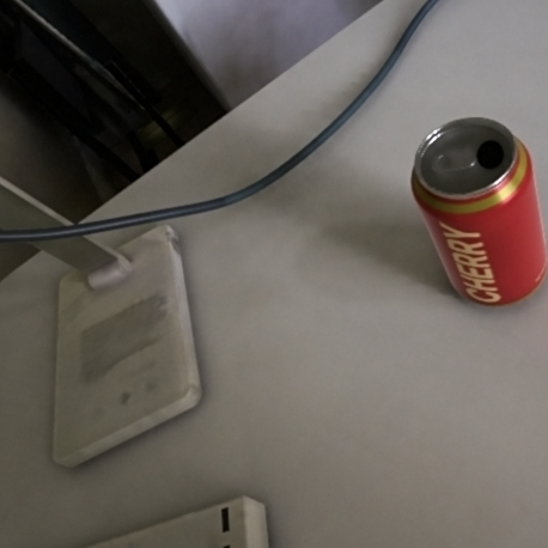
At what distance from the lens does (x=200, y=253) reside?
0.52 metres

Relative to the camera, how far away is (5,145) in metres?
1.29

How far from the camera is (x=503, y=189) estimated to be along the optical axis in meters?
0.28

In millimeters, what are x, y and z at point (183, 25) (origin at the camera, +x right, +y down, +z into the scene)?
(-182, -501, 1112)

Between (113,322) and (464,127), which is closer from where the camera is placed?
(464,127)

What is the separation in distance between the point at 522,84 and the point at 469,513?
332 millimetres

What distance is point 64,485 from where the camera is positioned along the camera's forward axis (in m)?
0.46

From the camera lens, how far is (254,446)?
401 mm

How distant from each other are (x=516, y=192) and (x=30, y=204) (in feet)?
1.09

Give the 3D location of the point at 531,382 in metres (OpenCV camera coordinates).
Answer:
(0.154, 0.064, 0.338)

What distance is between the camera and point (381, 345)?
0.39 meters

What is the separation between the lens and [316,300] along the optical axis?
0.44 metres

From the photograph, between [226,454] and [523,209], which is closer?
[523,209]

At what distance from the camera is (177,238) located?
0.53 m

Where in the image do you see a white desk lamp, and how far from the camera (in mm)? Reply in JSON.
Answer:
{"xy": [113, 358], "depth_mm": 475}

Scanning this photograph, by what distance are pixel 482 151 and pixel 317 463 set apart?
219mm

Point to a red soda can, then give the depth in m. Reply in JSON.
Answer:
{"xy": [479, 186], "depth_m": 0.279}

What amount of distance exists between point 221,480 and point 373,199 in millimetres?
235

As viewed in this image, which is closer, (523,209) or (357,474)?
(523,209)
